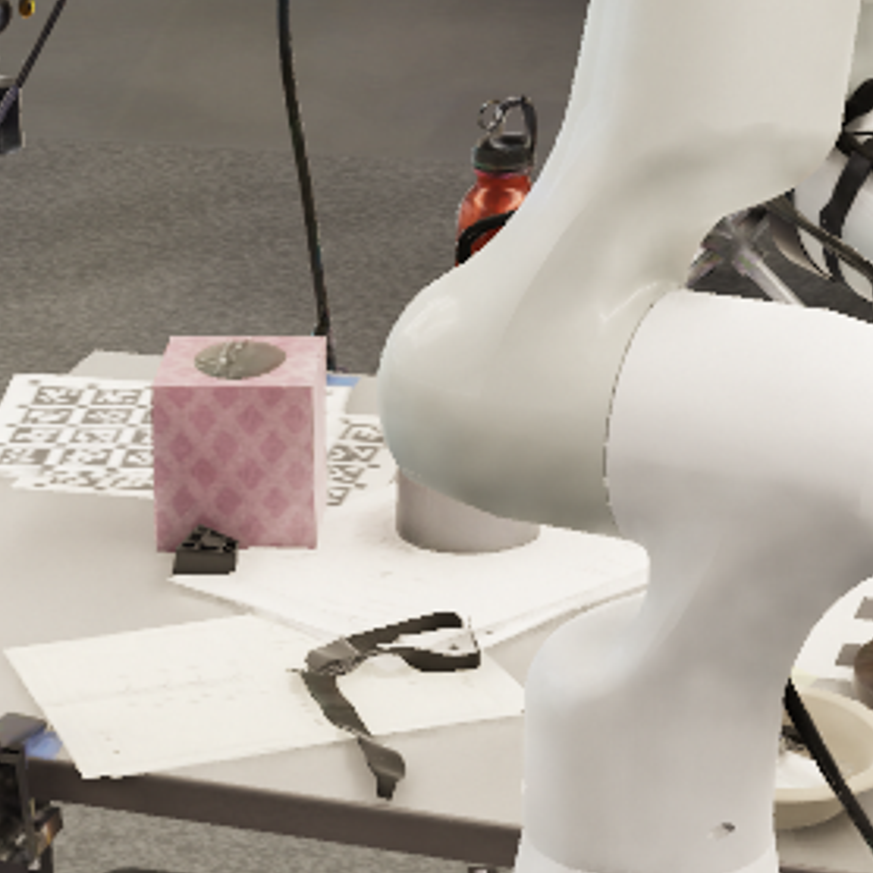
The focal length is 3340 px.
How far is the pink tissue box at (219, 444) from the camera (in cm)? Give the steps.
Physical size ≈ 12.9 cm
Edge pixels: (150, 444), (325, 444)
Size in pixels = 325 - 150 = 175 px
Distance = focal length · physical size / size in pixels = 3340 · 12.9 / 175 = 246.2 cm
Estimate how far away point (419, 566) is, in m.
2.34
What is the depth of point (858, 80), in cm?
173.9
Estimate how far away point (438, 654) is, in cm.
218.4
